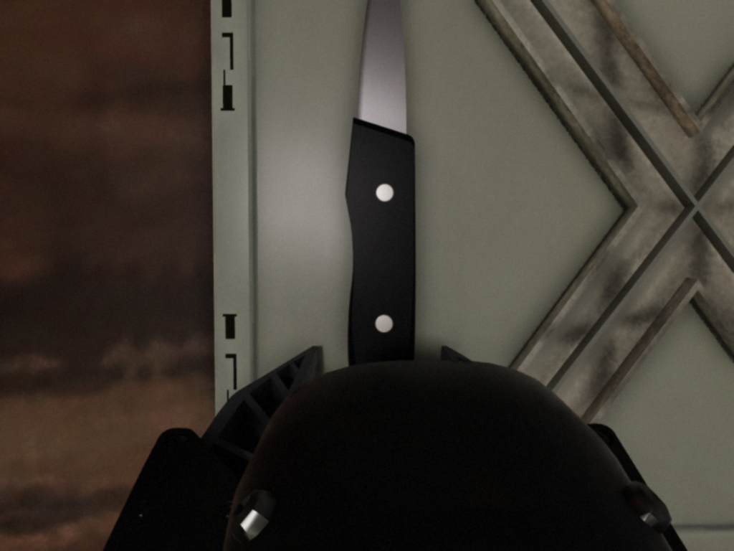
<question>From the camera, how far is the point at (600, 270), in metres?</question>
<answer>roughly 0.178 metres</answer>
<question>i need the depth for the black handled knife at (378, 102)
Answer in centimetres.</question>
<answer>roughly 17.2 centimetres</answer>
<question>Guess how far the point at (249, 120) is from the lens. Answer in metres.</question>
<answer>roughly 0.177 metres</answer>
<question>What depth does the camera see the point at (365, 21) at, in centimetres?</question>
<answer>roughly 17.1 centimetres</answer>
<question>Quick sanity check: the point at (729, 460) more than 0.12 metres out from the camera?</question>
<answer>yes</answer>
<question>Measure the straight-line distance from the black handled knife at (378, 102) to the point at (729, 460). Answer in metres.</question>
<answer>roughly 0.170 metres</answer>
